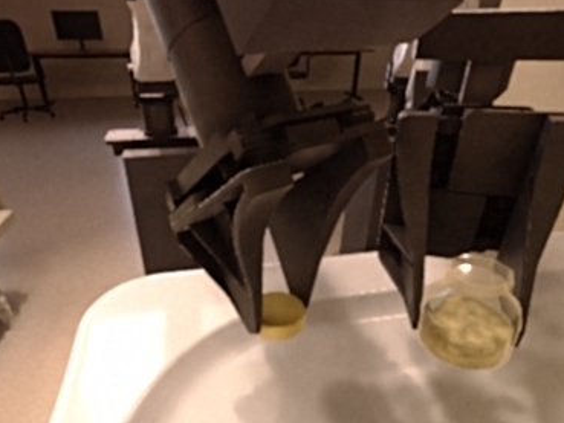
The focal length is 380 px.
<question>what is distance of the surface at (544, 313) to the camera
(Unit: meters) Roughly is fine.</question>
<answer>around 0.32 m</answer>
<question>what is distance of the bottle at (470, 338) to the camera
(Unit: meters) Roughly is fine.</question>
<answer>around 0.18 m</answer>
<question>what is distance of the surface at (488, 122) to the camera
(Unit: meters) Roughly is fine.</question>
<answer>around 0.23 m</answer>
